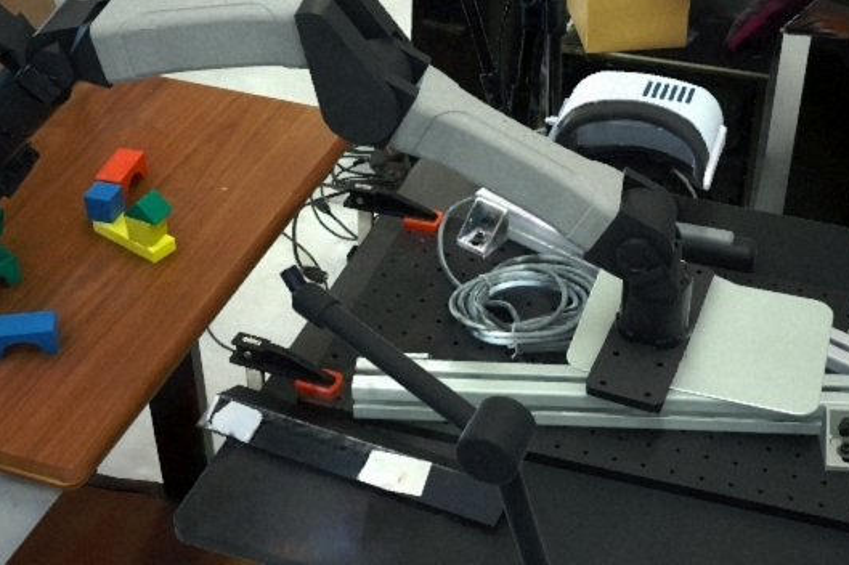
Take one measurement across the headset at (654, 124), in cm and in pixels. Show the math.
Real size ~ 17.2 cm
Endpoints: (563, 101), (725, 143)
Apparent size = sqrt((725 - 563)**2 + (143 - 101)**2) = 167 px
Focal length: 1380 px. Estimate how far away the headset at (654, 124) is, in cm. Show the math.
Distance from the camera = focal length * real size / apparent size = 1380 * 17.2 / 167 = 142.1 cm
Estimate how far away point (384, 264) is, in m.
1.402
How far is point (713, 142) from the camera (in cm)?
138.4
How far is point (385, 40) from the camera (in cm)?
114.1
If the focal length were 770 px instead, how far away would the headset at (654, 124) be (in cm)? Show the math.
Distance from the camera = focal length * real size / apparent size = 770 * 17.2 / 167 = 79.3 cm
